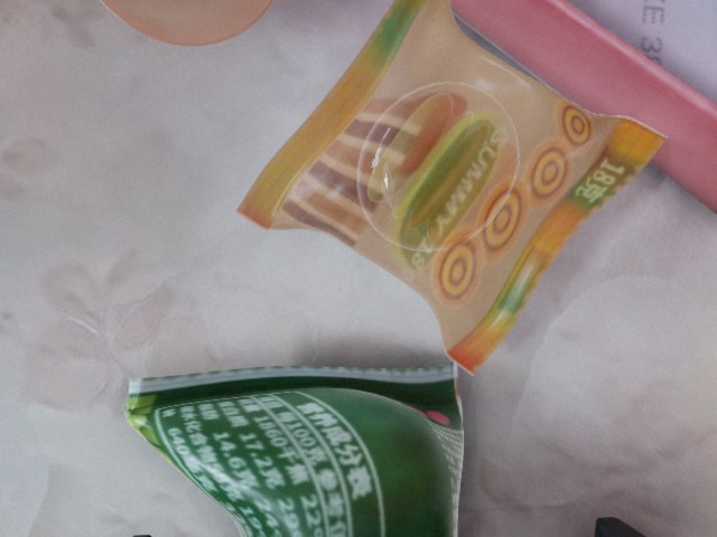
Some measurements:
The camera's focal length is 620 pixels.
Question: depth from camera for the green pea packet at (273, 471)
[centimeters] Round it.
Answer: The camera is 9 centimeters from the green pea packet at (273, 471).

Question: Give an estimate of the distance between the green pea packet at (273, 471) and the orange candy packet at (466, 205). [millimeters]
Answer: approx 50 millimeters

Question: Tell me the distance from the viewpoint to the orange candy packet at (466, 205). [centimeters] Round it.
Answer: Roughly 10 centimeters.

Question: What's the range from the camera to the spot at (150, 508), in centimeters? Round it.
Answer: About 12 centimeters from the camera.

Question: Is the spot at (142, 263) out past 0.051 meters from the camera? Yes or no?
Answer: Yes.

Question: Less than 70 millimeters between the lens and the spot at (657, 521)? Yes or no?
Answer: No.

